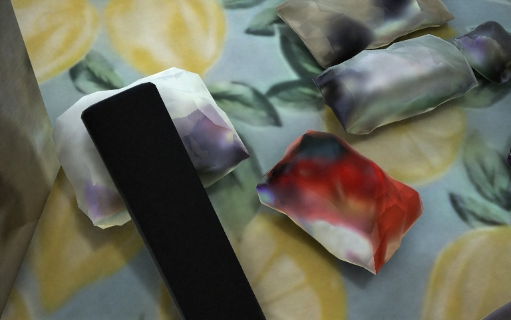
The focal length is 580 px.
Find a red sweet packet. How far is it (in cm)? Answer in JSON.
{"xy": [348, 227], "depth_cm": 22.2}
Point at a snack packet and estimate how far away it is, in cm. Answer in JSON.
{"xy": [396, 75], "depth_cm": 27.1}
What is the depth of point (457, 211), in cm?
26.4
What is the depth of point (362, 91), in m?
0.267
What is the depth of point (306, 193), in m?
0.229
